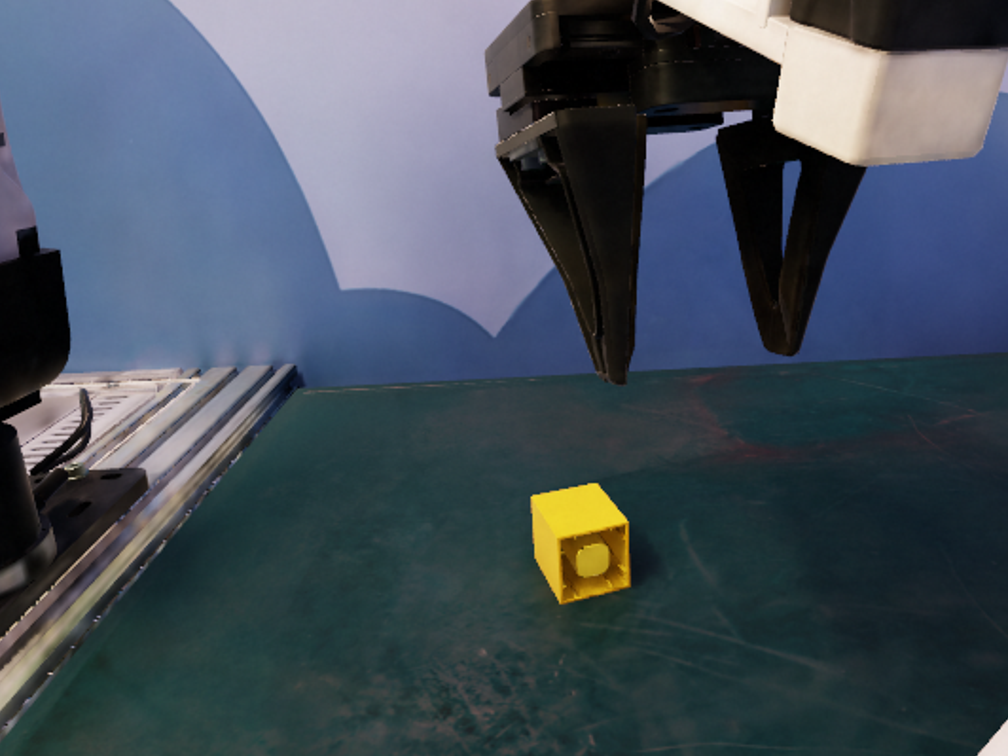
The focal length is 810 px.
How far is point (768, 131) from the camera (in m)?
0.250
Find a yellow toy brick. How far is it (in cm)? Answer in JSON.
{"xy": [571, 558], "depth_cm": 34.8}
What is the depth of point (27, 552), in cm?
34.7
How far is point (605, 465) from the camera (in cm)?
46.5
